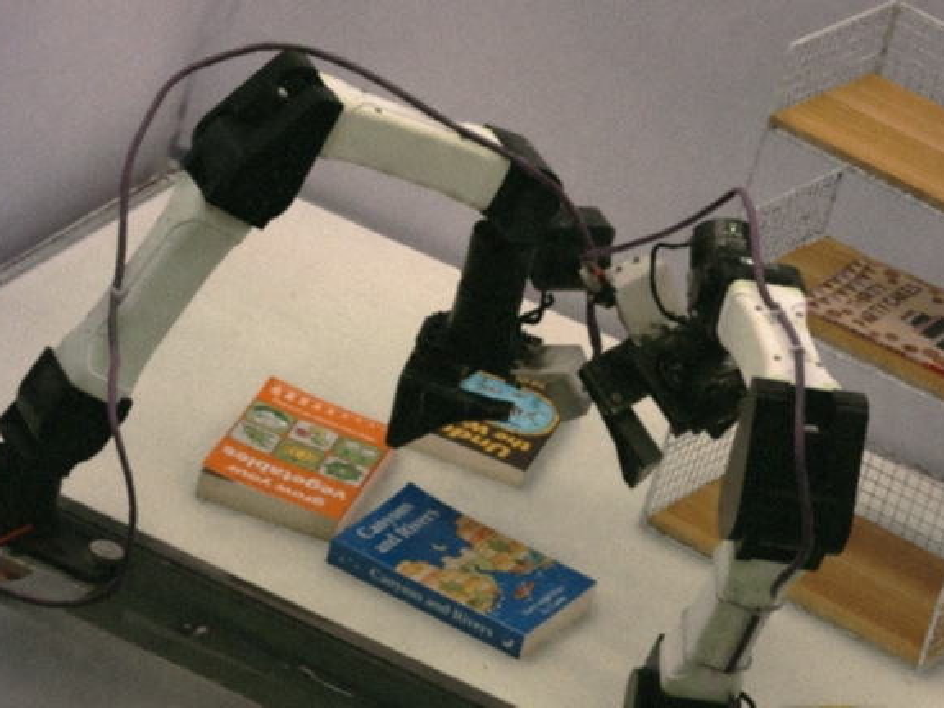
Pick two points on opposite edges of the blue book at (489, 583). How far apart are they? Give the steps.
Actual size: about 20.2 cm
Edge pixels: (362, 519), (568, 624)
Size in the image = sqrt((568 - 362)^2 + (624 - 519)^2) = 231 px
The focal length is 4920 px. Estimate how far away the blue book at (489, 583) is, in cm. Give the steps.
Depth = focal length * actual size / size in the image = 4920 * 20.2 / 231 = 430.2 cm
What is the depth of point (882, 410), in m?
4.68
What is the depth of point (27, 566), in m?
4.11
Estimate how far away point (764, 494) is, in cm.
372.4
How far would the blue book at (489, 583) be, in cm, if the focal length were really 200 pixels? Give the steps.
Depth = focal length * actual size / size in the image = 200 * 20.2 / 231 = 17.5 cm
